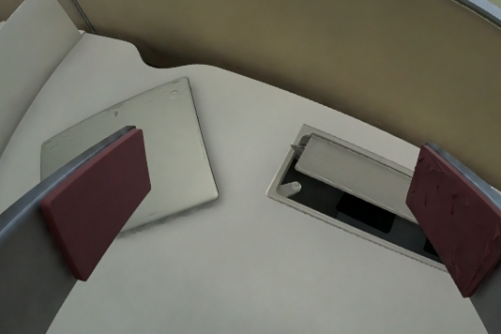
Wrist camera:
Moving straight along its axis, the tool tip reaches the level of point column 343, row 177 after 268 millimetres.
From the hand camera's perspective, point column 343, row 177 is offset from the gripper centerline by 144 millimetres down.
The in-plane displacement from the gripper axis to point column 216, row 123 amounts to 115 millimetres left and 92 millimetres down.
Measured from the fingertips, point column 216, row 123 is 401 millimetres away.
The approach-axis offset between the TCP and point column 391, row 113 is 372 millimetres.
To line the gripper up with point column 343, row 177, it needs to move 88 millimetres right.
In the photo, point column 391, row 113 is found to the right of the gripper.
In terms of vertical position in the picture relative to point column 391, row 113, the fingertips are further down.
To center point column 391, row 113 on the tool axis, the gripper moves 191 millimetres right and 71 millimetres down.
